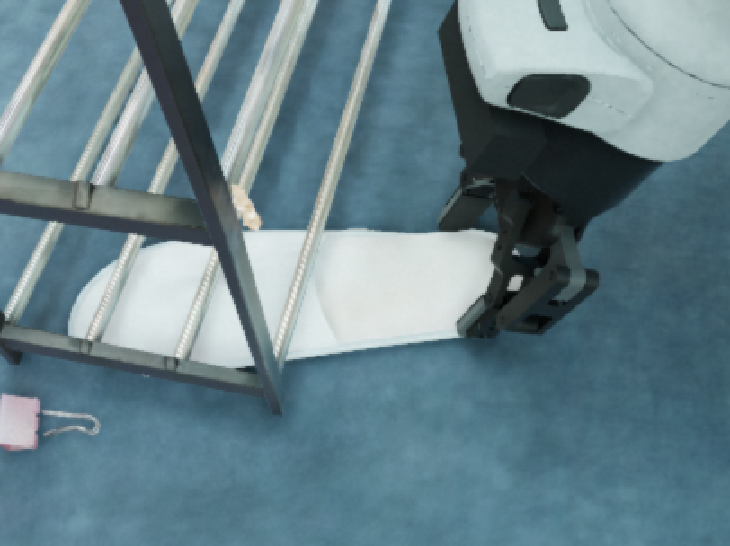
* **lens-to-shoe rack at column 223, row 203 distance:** 33.0 cm.
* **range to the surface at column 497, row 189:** 48.3 cm.
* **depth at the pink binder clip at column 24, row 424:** 49.9 cm.
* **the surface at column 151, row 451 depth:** 49.1 cm.
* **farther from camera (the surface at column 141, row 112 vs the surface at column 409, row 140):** The surface at column 409, row 140.
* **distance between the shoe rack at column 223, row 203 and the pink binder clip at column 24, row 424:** 25.6 cm.
